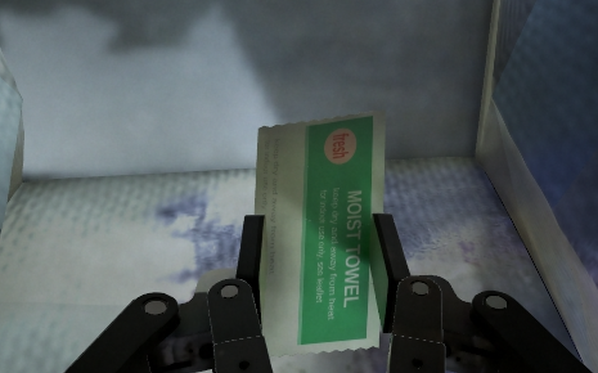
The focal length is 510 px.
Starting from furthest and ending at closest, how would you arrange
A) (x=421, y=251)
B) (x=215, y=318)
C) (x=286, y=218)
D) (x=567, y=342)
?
(x=421, y=251) > (x=567, y=342) > (x=286, y=218) > (x=215, y=318)

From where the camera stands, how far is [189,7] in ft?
1.03

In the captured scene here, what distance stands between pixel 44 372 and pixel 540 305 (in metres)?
0.26

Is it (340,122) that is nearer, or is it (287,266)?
(287,266)

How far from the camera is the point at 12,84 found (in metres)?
0.23

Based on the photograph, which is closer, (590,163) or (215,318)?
(215,318)

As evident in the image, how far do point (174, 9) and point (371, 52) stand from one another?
0.13 m

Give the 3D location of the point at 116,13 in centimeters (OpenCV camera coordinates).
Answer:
(-11.1, -10.5, 31.2)

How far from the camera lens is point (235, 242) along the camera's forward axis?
1.032ft

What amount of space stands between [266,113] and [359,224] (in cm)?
18.1

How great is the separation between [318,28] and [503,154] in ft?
0.46

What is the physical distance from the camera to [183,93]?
338mm

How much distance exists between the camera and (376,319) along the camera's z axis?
178mm

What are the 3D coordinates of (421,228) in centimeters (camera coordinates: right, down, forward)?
(7.8, 2.7, 33.0)

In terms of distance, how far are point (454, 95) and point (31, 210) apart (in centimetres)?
29.3

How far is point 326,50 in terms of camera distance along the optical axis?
33.8 cm

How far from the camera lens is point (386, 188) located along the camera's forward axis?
1.171 feet

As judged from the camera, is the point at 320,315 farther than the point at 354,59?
No

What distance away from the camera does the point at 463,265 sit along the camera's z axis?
1.003 ft

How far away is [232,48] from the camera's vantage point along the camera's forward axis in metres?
0.33

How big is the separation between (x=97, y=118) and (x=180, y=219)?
8.8 centimetres

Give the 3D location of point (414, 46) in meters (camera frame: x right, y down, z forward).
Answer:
(0.077, -0.093, 0.345)

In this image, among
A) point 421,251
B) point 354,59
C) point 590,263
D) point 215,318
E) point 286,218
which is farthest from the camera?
point 354,59
